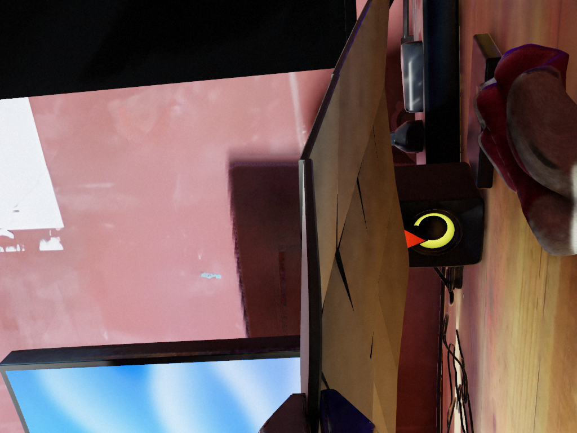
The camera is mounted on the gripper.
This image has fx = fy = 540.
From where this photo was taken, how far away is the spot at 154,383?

52.9 cm

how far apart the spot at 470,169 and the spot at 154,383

35.6 cm

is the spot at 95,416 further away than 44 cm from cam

yes

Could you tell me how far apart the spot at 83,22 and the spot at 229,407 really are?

38.7 cm

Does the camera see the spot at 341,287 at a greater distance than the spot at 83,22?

no

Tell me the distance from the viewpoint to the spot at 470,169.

46.5 cm

